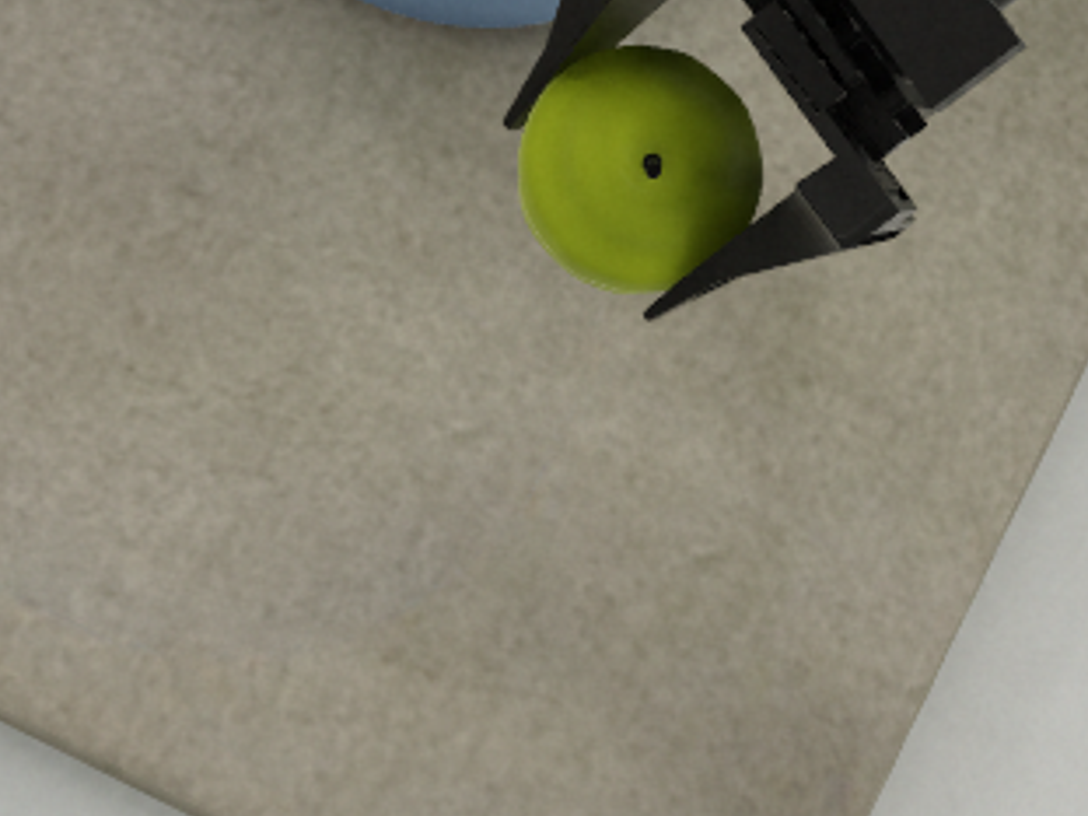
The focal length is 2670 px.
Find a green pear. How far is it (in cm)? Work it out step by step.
Location: (645, 148)
Opposite edges: (539, 241), (733, 88)
Span in pixels = sqrt((733 - 539)^2 + (241 - 88)^2) = 247 px
True span ≈ 6.9 cm
Depth = focal length * true span / span in pixels = 2670 * 6.9 / 247 = 74.6 cm
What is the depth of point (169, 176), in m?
0.873
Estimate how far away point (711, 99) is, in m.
0.738
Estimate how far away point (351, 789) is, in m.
0.859
